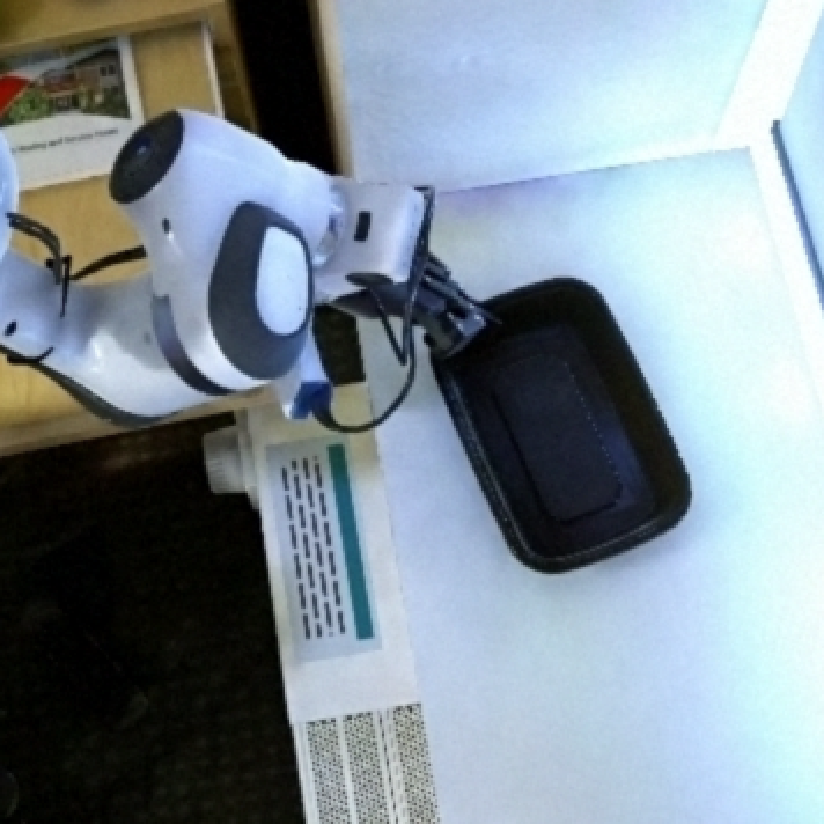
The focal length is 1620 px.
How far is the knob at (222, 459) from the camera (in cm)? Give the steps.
True span ≈ 5.7 cm
Edges: (218, 431), (227, 492)
Span in the image = √((227 - 218)² + (492 - 431)²) = 62 px
Depth = focal length · true span / span in the image = 1620 · 5.7 / 62 = 148.9 cm
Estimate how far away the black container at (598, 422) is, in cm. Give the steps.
True span ≈ 22.6 cm
Edges: (502, 294), (617, 555)
Span in the image = √((617 - 502)² + (555 - 294)²) = 285 px
Depth = focal length · true span / span in the image = 1620 · 22.6 / 285 = 128.5 cm
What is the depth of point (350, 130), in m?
1.25
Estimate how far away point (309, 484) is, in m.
1.45
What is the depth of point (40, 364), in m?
1.04
